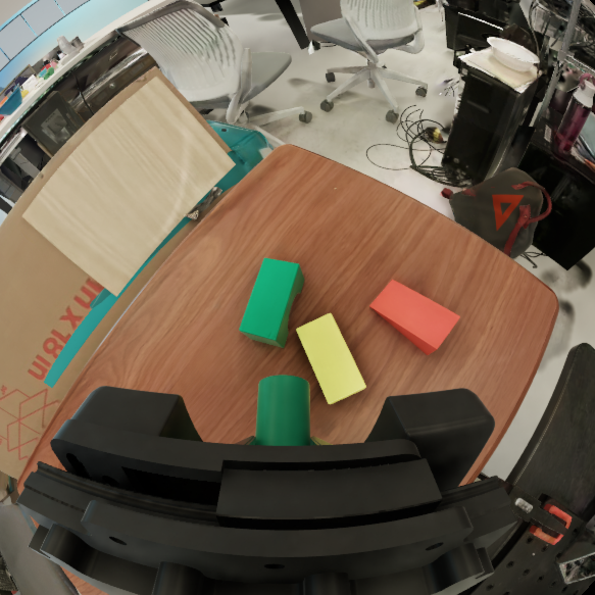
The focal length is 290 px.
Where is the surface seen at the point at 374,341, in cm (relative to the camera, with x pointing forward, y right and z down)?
(21.6, 5.8, 3.3)

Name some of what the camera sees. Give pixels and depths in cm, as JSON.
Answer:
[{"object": "cardboard panel", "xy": [27, 314], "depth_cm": 23.7}, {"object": "light wooden board", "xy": [135, 187], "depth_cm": 27.4}, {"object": "red wedge block", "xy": [416, 311], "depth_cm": 20.3}, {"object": "yellow rectangular block", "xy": [323, 342], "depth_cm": 20.7}, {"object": "light grey chair", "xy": [210, 68], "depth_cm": 75.2}]

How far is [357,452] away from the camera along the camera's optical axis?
0.120 ft

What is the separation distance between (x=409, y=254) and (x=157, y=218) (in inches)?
10.55

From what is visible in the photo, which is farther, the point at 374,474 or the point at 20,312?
the point at 20,312

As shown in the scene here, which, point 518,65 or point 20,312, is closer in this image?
point 20,312

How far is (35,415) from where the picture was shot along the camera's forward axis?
10.34 inches

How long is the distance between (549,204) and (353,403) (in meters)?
0.921

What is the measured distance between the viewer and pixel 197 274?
0.868 ft

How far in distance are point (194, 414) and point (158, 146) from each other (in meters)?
0.281

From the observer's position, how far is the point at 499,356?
7.58 inches

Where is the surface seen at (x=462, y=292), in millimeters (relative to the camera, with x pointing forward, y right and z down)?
(216, 136, -4)

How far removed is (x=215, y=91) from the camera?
82.2cm

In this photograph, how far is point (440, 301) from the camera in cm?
21.7

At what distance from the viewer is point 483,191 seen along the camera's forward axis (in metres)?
0.817

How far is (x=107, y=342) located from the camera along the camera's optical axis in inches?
10.11

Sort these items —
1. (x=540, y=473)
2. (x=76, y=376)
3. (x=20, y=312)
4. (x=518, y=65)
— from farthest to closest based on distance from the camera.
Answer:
(x=518, y=65), (x=76, y=376), (x=20, y=312), (x=540, y=473)

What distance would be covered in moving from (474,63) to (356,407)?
1.113 m
